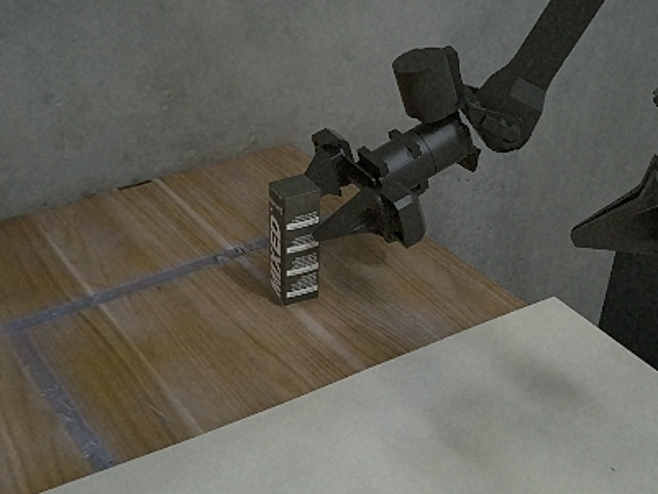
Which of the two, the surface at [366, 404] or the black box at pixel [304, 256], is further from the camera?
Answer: black box at pixel [304, 256]
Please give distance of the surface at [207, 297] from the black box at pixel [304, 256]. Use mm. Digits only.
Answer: 122
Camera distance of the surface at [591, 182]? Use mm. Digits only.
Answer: 1769
